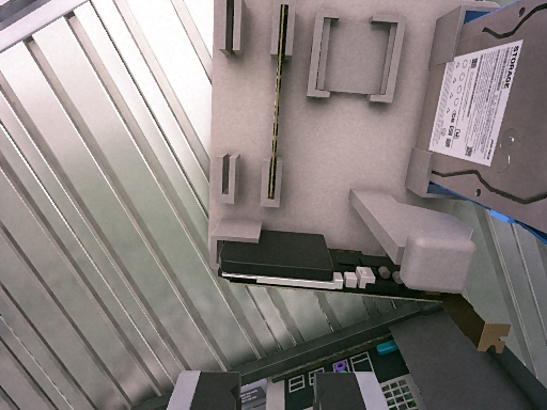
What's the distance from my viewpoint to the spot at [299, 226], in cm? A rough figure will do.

It's about 29 centimetres away.

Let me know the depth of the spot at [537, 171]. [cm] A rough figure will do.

The spot at [537, 171] sits about 15 centimetres away.

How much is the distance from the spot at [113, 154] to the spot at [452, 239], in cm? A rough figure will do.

~26 centimetres

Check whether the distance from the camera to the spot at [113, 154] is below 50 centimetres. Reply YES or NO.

YES.

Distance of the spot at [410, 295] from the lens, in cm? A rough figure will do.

23 centimetres, roughly.

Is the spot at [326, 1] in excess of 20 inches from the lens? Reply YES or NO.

NO.

